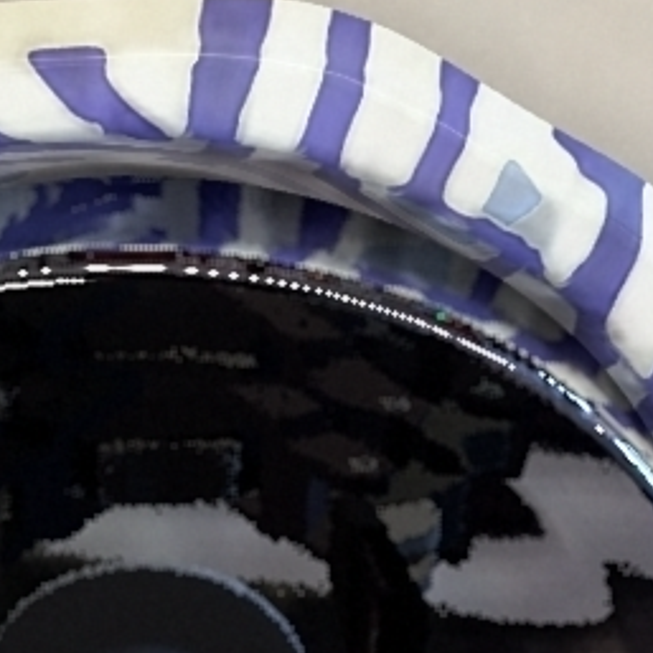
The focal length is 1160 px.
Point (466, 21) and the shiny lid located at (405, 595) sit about 6.4 centimetres from each other.
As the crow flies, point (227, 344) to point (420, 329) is 1.6 centimetres.
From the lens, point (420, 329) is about 10.0 centimetres away.
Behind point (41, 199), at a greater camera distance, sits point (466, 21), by 3.3 centimetres.
